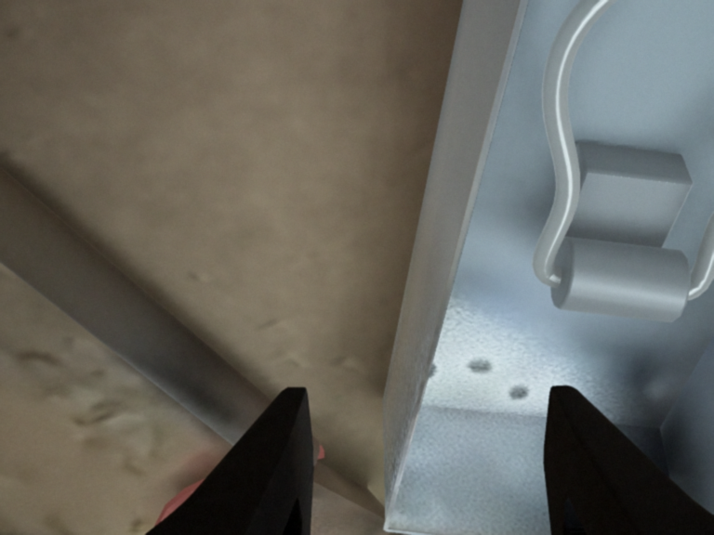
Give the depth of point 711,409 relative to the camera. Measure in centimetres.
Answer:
About 25.6 centimetres
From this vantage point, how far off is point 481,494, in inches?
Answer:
About 10.5 inches
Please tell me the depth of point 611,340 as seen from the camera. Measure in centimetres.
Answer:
About 26.5 centimetres
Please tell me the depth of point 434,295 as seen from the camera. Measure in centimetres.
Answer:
About 20.0 centimetres
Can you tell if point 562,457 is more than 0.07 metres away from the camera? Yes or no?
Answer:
Yes
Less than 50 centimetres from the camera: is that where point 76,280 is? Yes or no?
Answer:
Yes
